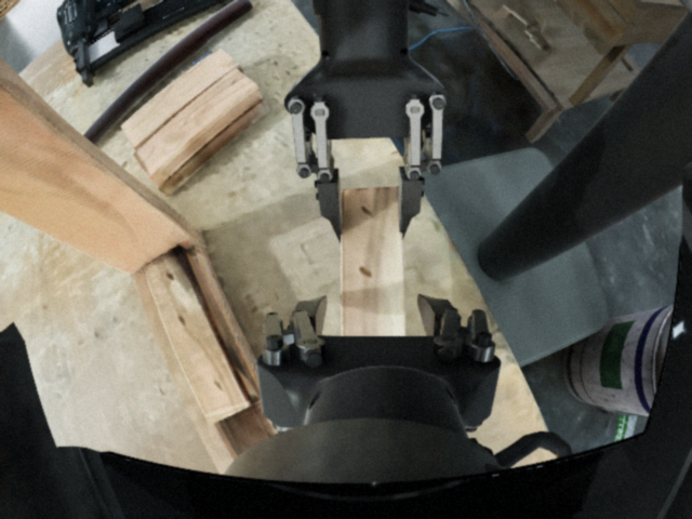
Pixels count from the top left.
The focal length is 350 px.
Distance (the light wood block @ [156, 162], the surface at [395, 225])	10.3 in
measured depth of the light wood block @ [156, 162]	13.0 in
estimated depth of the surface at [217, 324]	11.6 in
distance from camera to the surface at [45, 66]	18.9 in
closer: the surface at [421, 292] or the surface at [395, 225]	the surface at [395, 225]
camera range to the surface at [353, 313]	9.5 in
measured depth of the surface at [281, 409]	4.6 in
